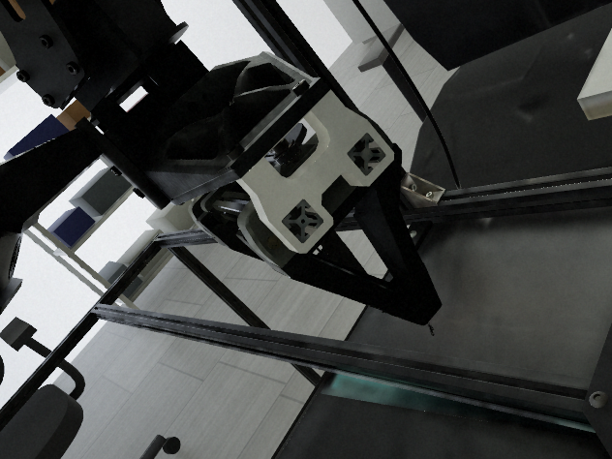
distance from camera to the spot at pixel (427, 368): 37.0cm
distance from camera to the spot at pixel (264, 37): 45.1cm
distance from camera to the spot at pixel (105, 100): 20.6cm
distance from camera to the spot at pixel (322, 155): 17.4cm
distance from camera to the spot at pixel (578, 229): 39.0cm
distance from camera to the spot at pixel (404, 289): 22.2cm
